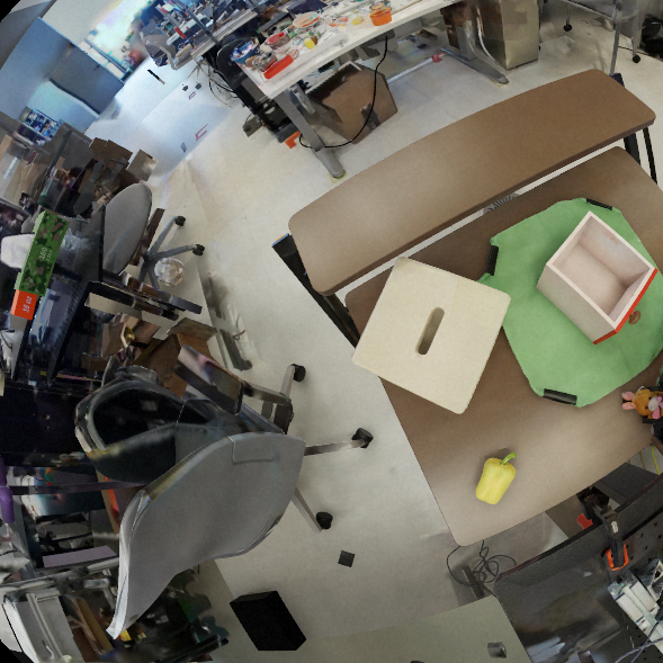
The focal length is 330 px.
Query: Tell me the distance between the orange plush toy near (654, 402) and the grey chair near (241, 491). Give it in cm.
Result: 79.5
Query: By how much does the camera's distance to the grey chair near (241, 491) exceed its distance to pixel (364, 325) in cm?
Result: 14.3
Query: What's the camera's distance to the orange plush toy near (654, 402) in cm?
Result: 27.3
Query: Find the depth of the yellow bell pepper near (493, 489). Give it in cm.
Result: 35.2
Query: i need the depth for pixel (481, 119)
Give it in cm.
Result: 37.2
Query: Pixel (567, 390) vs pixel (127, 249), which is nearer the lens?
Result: pixel (567, 390)
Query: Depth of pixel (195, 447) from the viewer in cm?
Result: 73.5
